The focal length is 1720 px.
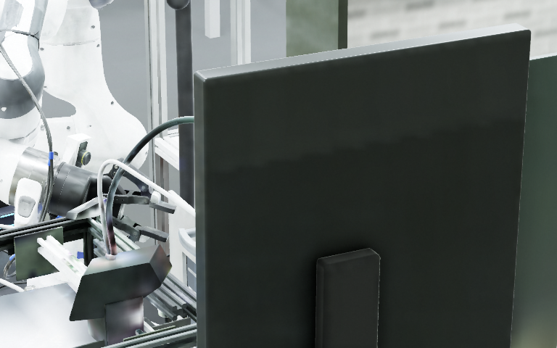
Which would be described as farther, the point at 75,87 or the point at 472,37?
the point at 75,87

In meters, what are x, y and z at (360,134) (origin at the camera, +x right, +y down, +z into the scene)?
(0.076, -0.037, 1.601)

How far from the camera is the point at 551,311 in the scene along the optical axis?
186.4 cm

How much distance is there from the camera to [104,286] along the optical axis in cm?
199.4

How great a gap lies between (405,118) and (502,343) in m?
0.297

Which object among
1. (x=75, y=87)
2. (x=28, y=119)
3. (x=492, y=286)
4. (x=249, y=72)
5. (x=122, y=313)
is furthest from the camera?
(x=75, y=87)

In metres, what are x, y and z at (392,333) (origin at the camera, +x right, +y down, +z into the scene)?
(0.113, 0.159, 1.702)

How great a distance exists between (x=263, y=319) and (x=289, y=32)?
541mm

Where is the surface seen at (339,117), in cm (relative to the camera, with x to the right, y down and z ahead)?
(5.6, -5.2, 158.4)

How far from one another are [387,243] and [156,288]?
1.487ft

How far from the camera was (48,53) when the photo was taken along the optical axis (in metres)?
2.876

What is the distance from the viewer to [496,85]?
5.421ft

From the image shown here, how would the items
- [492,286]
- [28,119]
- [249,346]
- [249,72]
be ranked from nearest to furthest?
[249,72], [249,346], [492,286], [28,119]

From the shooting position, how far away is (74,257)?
221.8cm

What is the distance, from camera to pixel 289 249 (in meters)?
1.610

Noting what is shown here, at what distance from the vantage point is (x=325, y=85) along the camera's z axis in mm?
1565

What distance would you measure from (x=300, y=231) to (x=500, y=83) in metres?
0.243

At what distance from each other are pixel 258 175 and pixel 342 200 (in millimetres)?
97

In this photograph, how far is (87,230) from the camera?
91.31 inches

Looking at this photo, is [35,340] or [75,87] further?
[75,87]

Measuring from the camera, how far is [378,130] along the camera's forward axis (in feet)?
5.277

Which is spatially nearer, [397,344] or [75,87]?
[397,344]

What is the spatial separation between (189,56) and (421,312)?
149.3cm
